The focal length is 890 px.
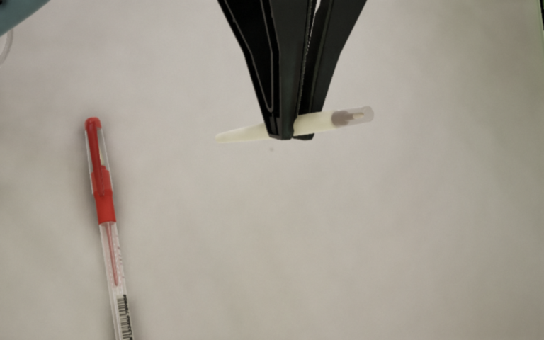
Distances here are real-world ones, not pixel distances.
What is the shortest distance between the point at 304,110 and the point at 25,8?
0.170 meters

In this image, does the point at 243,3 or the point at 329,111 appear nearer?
the point at 329,111

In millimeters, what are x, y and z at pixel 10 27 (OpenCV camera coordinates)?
(-130, -70, 440)

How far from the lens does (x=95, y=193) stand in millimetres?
506

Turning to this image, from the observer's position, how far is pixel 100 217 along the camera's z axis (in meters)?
0.501

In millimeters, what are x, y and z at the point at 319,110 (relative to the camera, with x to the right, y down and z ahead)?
(18, -22, 329)

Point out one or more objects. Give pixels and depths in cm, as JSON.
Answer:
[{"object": "clear red pen", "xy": [108, 234], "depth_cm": 49.8}, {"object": "white pen", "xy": [316, 122], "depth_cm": 31.0}]

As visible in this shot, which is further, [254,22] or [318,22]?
[254,22]

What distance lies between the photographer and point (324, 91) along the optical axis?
0.326 metres

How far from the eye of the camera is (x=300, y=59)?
31.6 cm

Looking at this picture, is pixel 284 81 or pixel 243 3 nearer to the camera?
pixel 284 81

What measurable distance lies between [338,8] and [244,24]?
0.044m

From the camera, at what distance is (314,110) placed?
0.328 m

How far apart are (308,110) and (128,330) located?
211mm

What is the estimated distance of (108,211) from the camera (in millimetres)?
502

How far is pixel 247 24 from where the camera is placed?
1.113 ft

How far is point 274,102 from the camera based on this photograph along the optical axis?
328 millimetres
